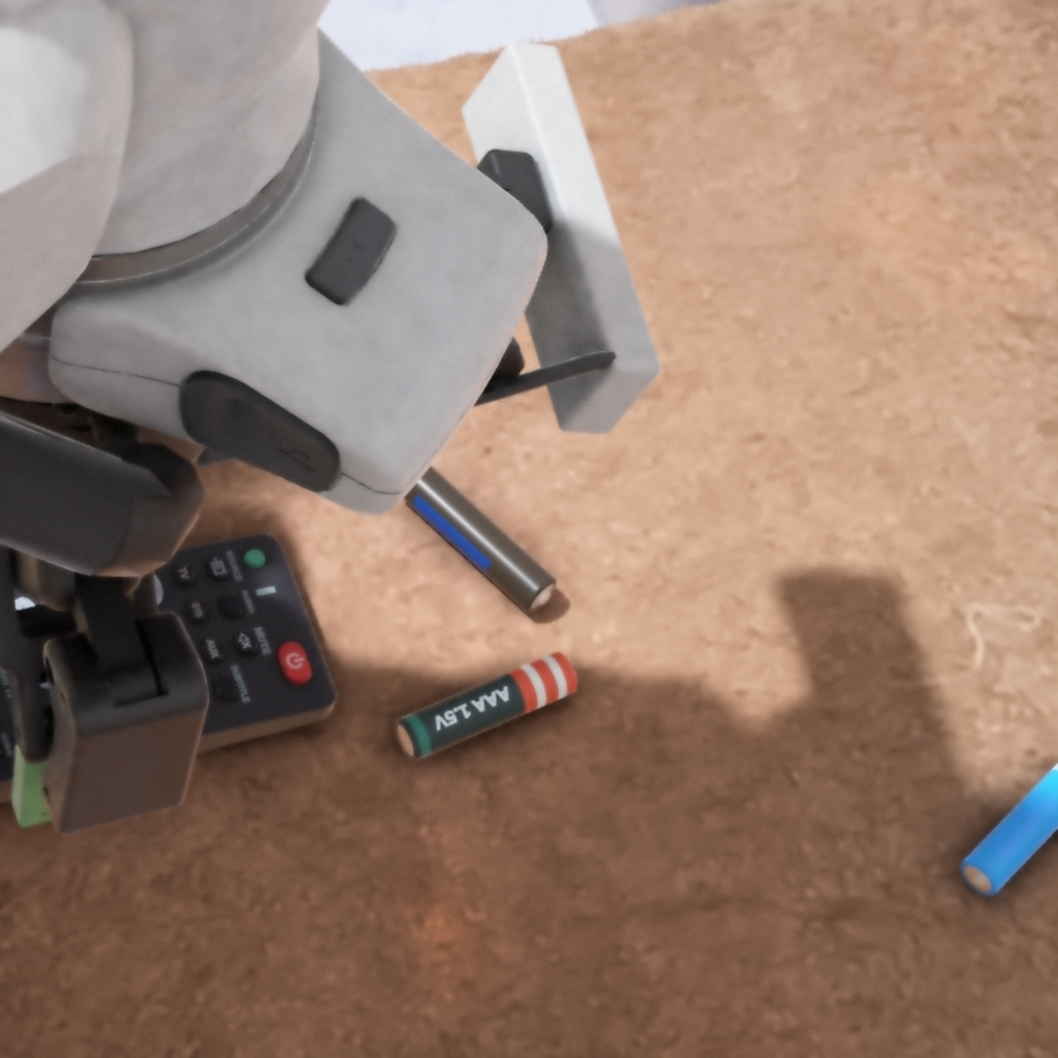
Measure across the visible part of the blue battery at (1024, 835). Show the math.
Real span: about 1.0 cm
Edges: (1006, 817), (1038, 848)
Span in the image = sqrt((1038 - 1006)^2 + (848 - 817)^2) = 45 px
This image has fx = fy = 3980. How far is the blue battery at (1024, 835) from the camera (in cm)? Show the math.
Distance from the camera = focal length * real span / span in the image = 3980 * 1.0 / 45 = 88.4 cm
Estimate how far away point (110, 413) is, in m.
0.709
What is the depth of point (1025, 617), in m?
0.963
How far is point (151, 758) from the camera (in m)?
0.789
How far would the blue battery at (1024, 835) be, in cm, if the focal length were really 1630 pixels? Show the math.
Distance from the camera = focal length * real span / span in the image = 1630 * 1.0 / 45 = 36.2 cm
